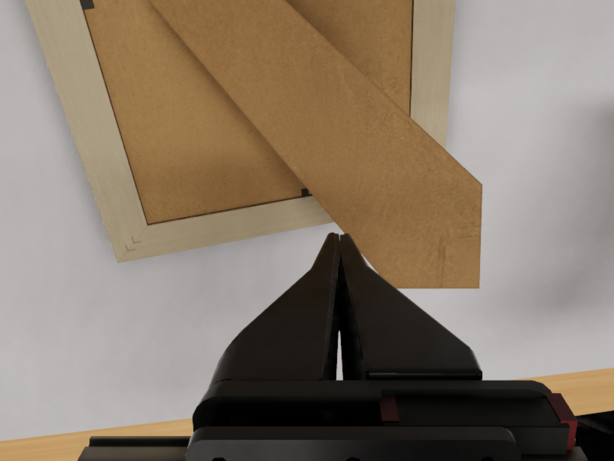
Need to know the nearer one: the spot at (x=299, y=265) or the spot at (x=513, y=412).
The spot at (x=513, y=412)
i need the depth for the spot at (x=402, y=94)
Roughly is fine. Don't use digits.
Thirty-three centimetres
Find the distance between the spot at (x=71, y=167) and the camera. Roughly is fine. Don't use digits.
Thirty-three centimetres
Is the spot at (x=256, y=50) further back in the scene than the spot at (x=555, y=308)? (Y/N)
N
